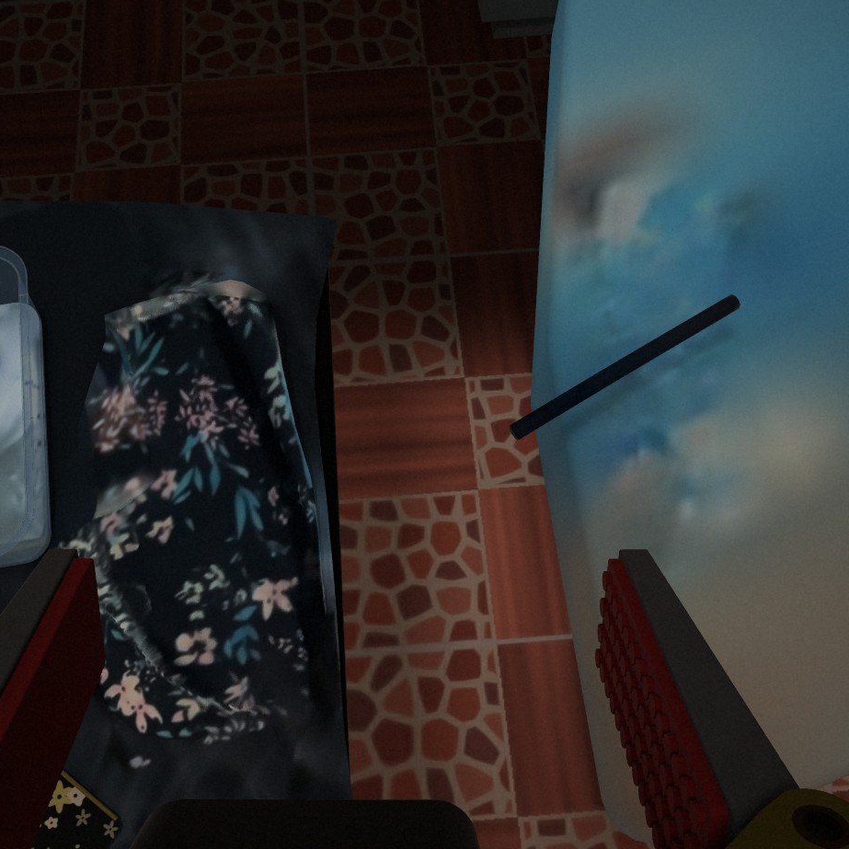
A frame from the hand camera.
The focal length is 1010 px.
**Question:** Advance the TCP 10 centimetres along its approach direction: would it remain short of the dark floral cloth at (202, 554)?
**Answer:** Yes.

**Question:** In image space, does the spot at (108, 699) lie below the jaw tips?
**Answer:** Yes.

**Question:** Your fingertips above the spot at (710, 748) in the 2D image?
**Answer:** Yes.

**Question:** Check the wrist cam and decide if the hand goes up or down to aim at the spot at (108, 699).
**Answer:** down

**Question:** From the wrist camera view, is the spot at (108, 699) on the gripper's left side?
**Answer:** Yes.

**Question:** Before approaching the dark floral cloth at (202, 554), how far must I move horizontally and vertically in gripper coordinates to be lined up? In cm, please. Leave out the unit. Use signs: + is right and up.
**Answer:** (-9.6, -20.5)

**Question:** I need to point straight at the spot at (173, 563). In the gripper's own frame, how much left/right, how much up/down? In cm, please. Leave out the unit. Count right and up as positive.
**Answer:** (-11.2, -20.8)

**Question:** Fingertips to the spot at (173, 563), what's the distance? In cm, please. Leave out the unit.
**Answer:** 41.5

